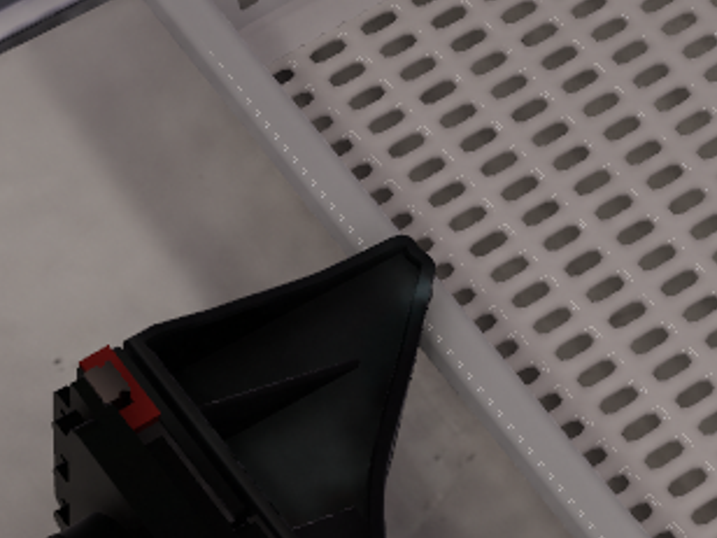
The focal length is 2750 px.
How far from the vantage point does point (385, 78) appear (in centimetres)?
79.7

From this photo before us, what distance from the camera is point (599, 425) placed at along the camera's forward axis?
73.8cm

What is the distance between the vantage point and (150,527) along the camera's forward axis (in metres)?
0.559

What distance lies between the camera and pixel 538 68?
2.620 ft

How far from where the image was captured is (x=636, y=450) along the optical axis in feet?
2.409

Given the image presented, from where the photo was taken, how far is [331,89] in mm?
794

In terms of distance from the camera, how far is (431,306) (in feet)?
2.082

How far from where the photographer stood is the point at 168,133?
0.800 meters
